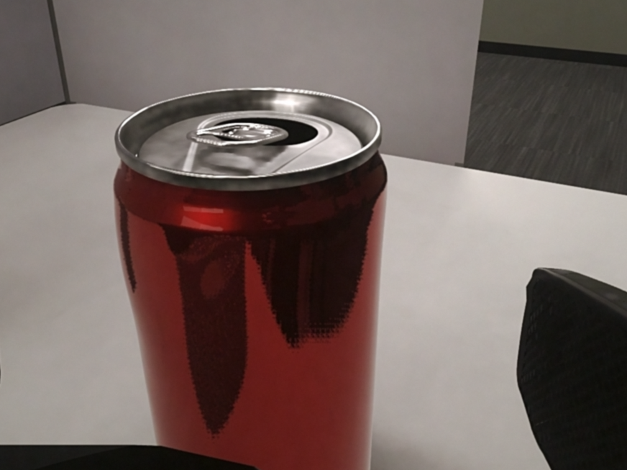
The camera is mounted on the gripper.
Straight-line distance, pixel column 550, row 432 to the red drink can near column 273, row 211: 0.057 m.
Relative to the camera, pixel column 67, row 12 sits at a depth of 0.592 m.
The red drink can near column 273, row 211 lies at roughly 0.111 m from the camera.
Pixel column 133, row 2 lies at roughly 0.556 m from the camera.
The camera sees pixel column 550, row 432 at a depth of 0.096 m.
